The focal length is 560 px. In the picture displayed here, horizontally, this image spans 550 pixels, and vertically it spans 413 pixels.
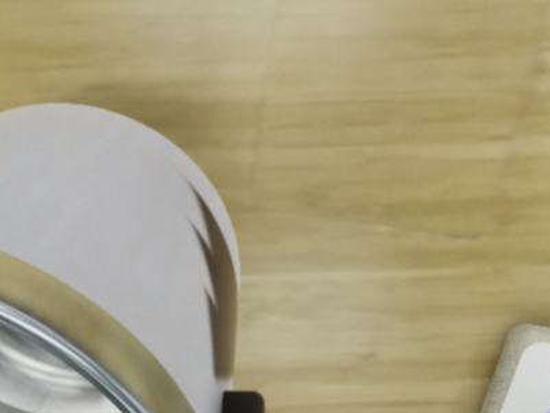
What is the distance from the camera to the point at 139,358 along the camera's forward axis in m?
0.068

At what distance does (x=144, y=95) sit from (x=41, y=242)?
0.133 m

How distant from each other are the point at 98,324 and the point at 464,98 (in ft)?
0.561

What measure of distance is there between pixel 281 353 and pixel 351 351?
2.9 centimetres

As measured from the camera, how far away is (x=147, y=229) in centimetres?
9.3

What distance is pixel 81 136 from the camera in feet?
0.363

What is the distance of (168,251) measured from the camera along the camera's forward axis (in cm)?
9.4

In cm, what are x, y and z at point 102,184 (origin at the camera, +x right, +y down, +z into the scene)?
(-3.0, -0.4, 9.5)

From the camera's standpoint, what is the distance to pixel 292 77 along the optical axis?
196mm

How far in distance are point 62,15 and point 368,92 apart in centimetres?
11.0

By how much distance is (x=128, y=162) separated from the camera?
0.360ft

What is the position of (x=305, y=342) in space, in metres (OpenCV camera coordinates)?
(0.012, 0.055, 0.234)

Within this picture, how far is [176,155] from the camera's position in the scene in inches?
5.18

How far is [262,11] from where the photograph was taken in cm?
18.8

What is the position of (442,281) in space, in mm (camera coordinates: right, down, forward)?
(66, 29, 227)

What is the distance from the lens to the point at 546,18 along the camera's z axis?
0.635 feet

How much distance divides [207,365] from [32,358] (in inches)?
3.73

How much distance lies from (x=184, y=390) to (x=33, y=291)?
24 millimetres
